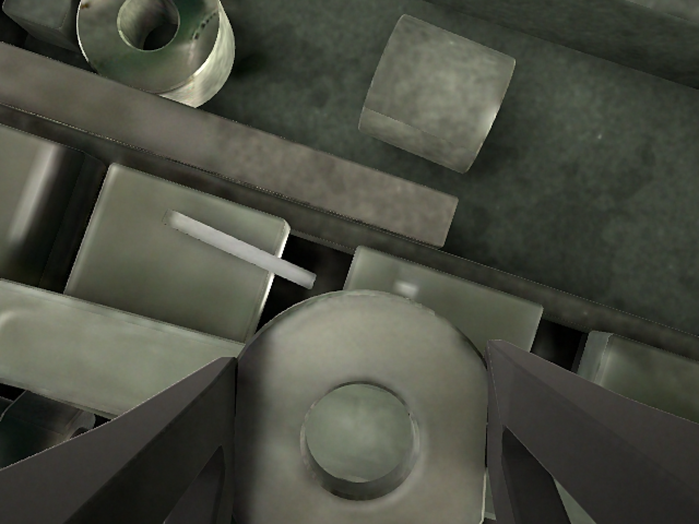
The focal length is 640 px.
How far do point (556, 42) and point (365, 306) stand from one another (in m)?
0.14

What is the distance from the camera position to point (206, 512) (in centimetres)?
8.7

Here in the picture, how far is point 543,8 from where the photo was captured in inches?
7.06

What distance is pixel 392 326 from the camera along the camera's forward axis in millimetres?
99

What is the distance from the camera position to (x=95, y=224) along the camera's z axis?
14.9 centimetres

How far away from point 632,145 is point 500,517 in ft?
0.47

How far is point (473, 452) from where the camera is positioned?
3.88 inches

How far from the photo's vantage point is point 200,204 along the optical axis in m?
0.15

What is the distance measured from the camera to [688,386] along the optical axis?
146 millimetres

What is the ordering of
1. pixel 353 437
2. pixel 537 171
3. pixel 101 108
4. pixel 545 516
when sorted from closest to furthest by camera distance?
pixel 545 516, pixel 353 437, pixel 101 108, pixel 537 171

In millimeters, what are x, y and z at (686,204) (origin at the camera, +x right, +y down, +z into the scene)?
(102, -17, 194)

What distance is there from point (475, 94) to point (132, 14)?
0.329 feet

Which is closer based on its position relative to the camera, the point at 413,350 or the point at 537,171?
the point at 413,350

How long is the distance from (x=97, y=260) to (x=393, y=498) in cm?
9.0

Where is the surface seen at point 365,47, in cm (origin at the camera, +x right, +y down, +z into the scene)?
(0.5, -6.6, 19.7)

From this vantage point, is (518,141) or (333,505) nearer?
(333,505)

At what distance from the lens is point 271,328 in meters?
0.10
